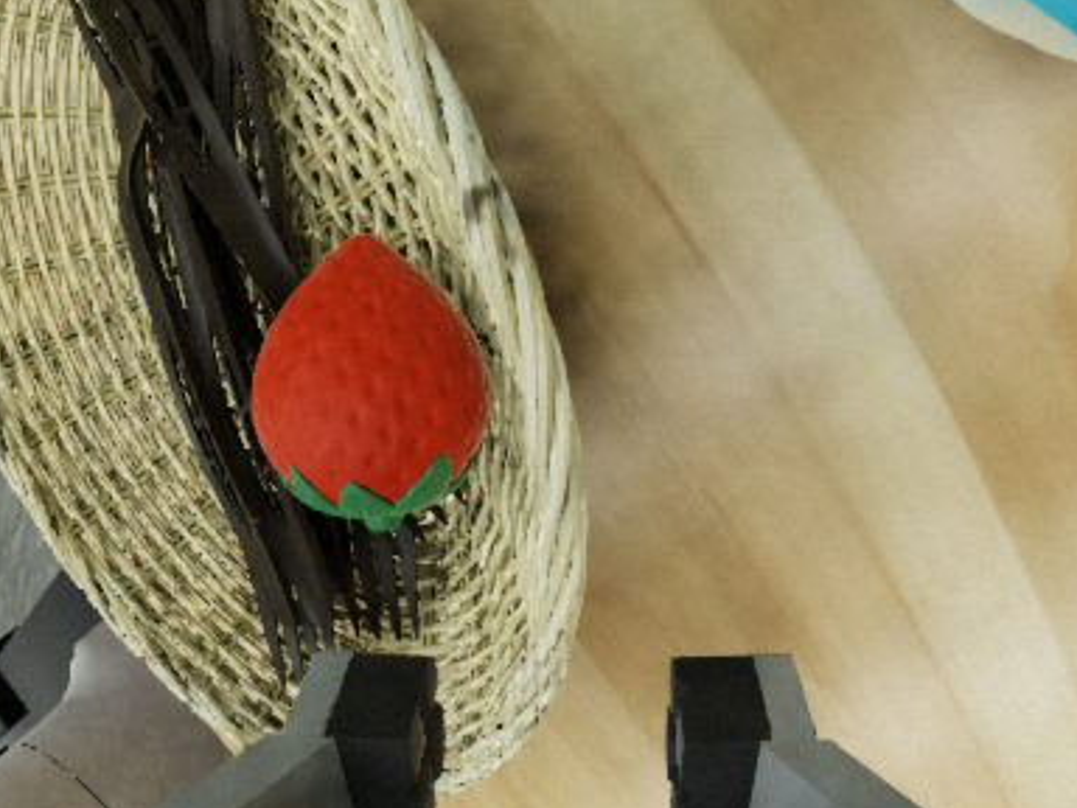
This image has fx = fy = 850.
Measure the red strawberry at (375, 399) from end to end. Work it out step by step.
True span ≈ 4.5 cm
Edges: (283, 307), (459, 483)
Span in the image = sqrt((459 - 283)^2 + (483 - 307)^2) = 249 px
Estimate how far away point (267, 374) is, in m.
0.140
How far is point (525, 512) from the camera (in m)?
0.165
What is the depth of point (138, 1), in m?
0.142
